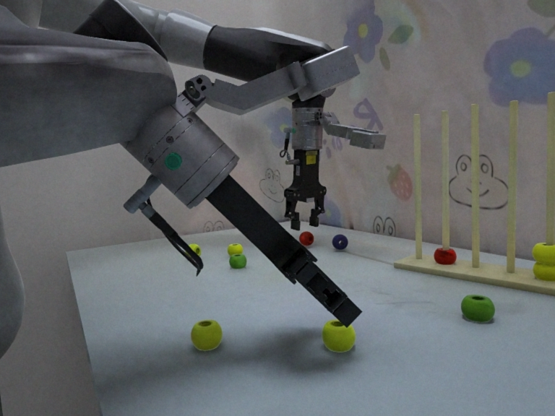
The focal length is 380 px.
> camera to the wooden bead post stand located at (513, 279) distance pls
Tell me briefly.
Close to 46.6 cm.
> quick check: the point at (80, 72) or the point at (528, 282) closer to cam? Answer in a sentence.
The point at (80, 72) sits closer.
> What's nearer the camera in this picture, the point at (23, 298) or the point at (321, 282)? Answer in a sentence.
Pretty sure it's the point at (321, 282).
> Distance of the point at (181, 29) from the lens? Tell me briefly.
Roughly 65.9 cm.
